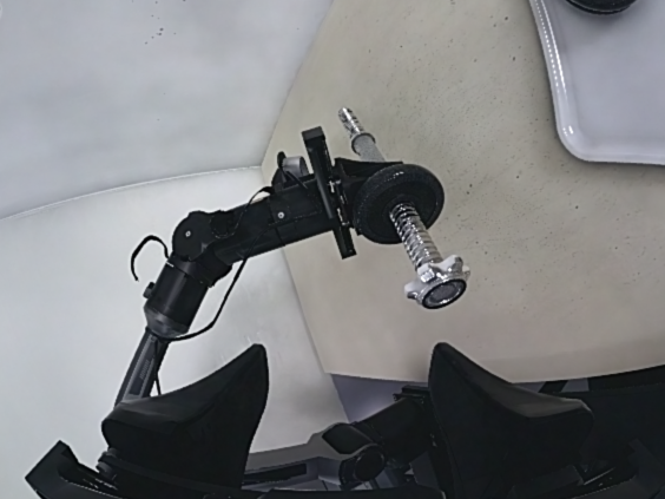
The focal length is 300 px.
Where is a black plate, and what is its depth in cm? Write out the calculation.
Location: (367, 203)
Edge pixels: (356, 224), (440, 181)
Size in the image = √((440 - 356)² + (224 - 181)²) = 94 px
Real size ≈ 8.9 cm
Depth = focal length × real size / size in the image = 300 × 8.9 / 94 = 28.4 cm
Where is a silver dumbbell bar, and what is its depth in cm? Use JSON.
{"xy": [426, 247], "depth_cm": 23.2}
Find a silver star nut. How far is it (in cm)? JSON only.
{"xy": [414, 290], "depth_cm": 21.5}
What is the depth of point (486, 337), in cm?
33.9
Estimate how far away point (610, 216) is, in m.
0.189
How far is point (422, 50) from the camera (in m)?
0.321
